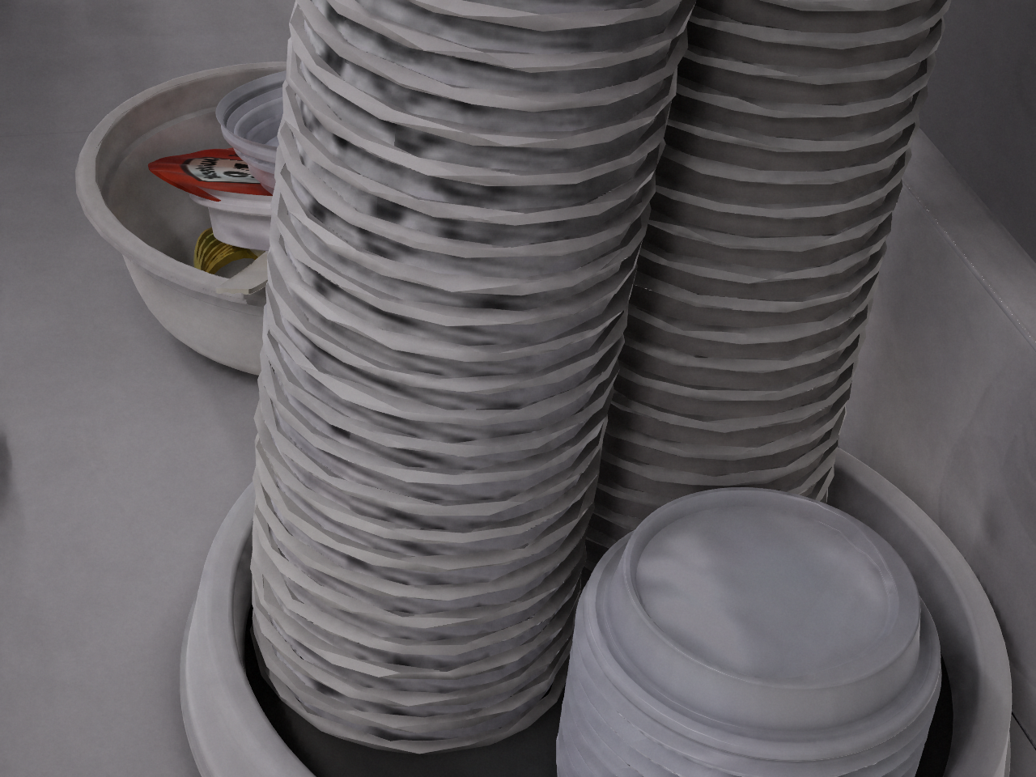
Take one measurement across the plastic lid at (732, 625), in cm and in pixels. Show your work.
True size ≈ 9.0 cm
Edges: (581, 594), (941, 669)
Size in pixels = √((941 - 581)² + (669 - 594)²) = 368 px
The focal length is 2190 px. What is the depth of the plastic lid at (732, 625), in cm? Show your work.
Distance = focal length · true size / size in pixels = 2190 · 9.0 / 368 = 53.6 cm
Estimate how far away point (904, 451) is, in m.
0.681
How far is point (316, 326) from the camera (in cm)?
51.0
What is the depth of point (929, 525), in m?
0.644
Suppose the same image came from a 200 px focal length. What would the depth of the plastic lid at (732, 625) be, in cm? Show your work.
Distance = focal length · true size / size in pixels = 200 · 9.0 / 368 = 4.9 cm
